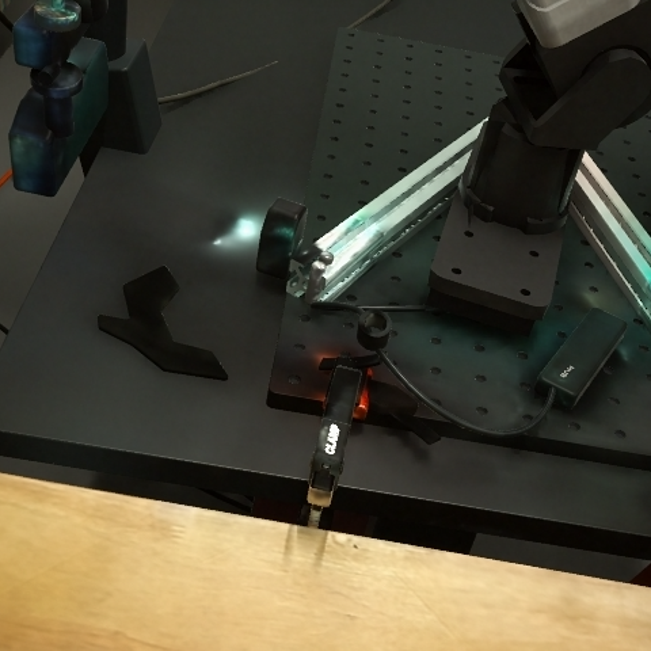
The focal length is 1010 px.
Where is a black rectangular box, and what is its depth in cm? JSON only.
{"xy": [579, 351], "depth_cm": 57.1}
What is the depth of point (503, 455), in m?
0.535
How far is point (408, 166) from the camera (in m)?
0.718
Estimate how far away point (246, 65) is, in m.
0.817
